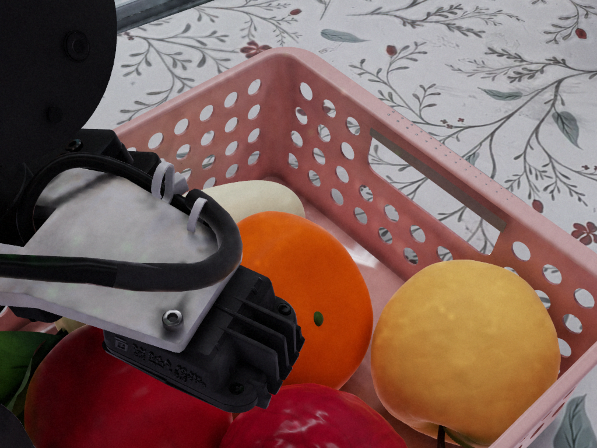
In this picture, how far from the camera is the round yellow produce near (x=459, y=352), in centimetres? Tell me briefly. Depth: 33.7 cm.
From where this photo was taken, how far away is pixel (x=348, y=305), in centimetres? Tell me briefly. Roughly 36.5 cm.
What's the as-the-crow-flies distance from the round yellow produce near (x=459, y=352) to pixel (x=574, y=276), in centimetres? Tell me briefly. My estimate is 6.2 cm.
Please compute the straight-line distance between pixel (x=386, y=309) and pixel (x=32, y=146). (Unit: centimetres) Tell me briefly. Around 21.2 cm.
Length of the straight line joining pixel (x=325, y=355) and pixel (x=348, y=305), in centimetres? Tell me briefly. Around 2.3 cm, point to point.
which one closer to camera, pixel (x=519, y=268) or pixel (x=32, y=146)? Tell me briefly. Pixel (x=32, y=146) is in front.
So how far is pixel (x=519, y=268) from pixel (x=74, y=259), in centimetres? Tell me briefly. Just about 23.9 cm.
How far back from pixel (x=74, y=259) is pixel (x=386, y=309) along the optical axis, in centimetres? Tell me briefly. The gap is 17.9 cm.
